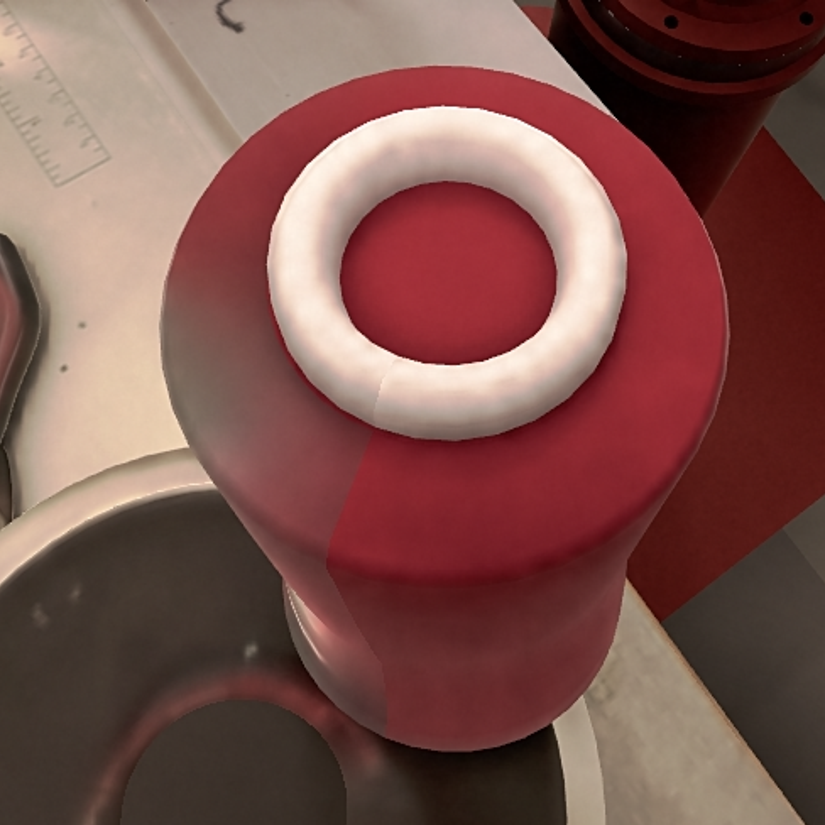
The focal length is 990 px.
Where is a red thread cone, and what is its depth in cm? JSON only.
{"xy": [382, 252], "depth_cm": 6.7}
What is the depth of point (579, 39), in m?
0.48
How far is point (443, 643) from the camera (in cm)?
8.8
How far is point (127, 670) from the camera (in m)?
0.16
